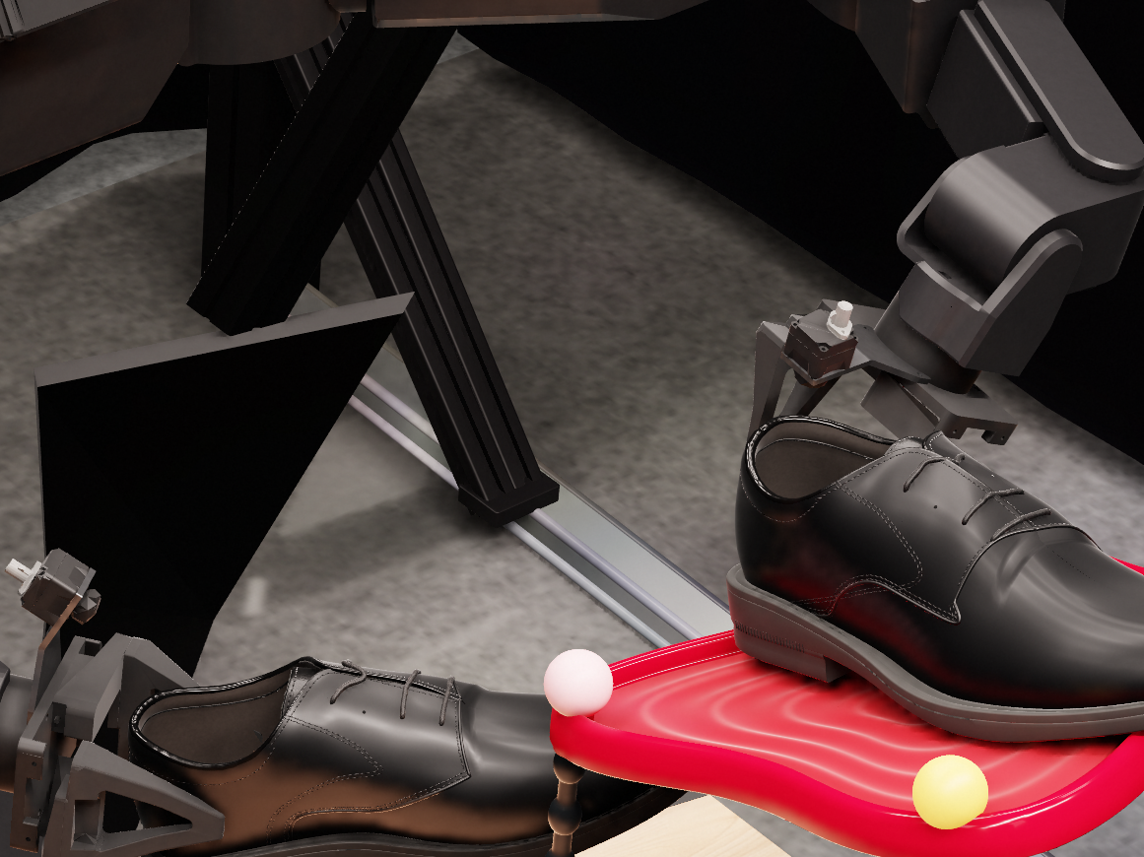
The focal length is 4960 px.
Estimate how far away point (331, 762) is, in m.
2.357
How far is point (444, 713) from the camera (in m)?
2.360
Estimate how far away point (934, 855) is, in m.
2.028
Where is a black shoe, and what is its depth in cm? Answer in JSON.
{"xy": [854, 511], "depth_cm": 216.7}
